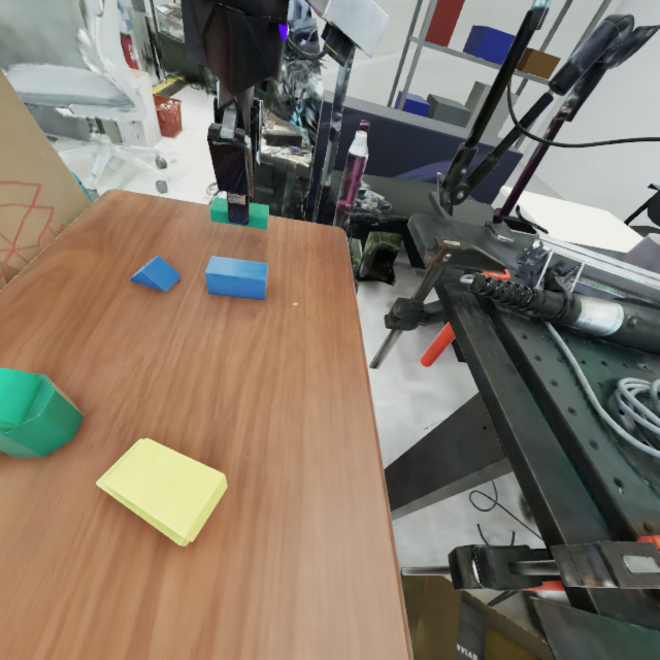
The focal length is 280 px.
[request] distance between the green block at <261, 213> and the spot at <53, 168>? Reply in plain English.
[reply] The spot at <53, 168> lies at a distance from the green block at <261, 213> of about 252 mm.
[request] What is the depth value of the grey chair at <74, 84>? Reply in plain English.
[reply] The image puts the grey chair at <74, 84> at a depth of 1380 mm.
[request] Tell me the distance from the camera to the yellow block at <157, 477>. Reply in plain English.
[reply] The camera sees the yellow block at <157, 477> at a depth of 151 mm.
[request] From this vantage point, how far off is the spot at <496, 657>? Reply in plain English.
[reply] The scene depth at the spot at <496, 657> is 710 mm.
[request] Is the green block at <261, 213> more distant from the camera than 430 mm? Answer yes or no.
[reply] No.
